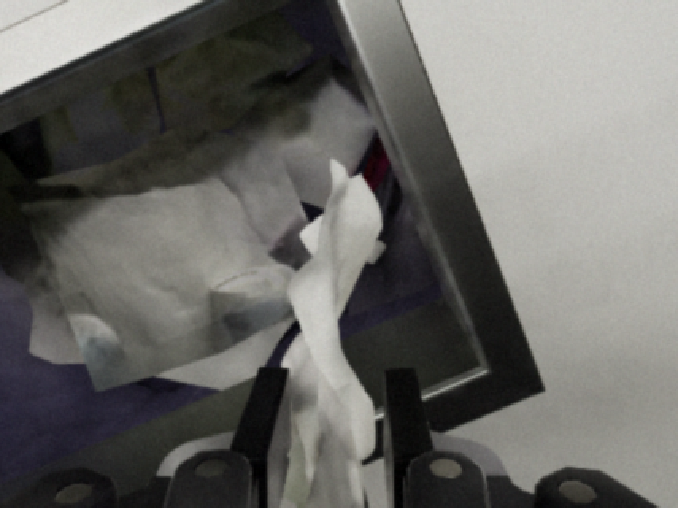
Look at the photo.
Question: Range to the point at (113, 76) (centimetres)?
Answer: 25.3cm

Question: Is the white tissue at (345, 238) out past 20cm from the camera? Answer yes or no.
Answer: no

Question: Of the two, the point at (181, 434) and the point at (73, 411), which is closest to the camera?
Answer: the point at (181, 434)

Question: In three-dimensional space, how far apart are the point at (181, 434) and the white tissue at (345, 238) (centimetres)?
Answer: 19.6cm

